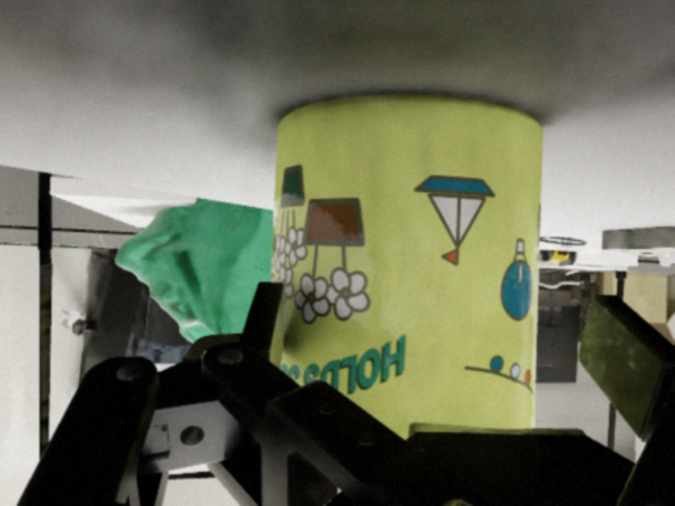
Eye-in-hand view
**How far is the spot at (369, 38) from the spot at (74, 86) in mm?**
around 88 mm

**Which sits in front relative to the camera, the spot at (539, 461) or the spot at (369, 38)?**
the spot at (539, 461)

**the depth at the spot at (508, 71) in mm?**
around 128 mm

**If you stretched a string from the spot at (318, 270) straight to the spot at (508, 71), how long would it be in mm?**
around 67 mm

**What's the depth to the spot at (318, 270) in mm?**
around 151 mm

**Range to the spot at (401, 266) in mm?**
around 142 mm

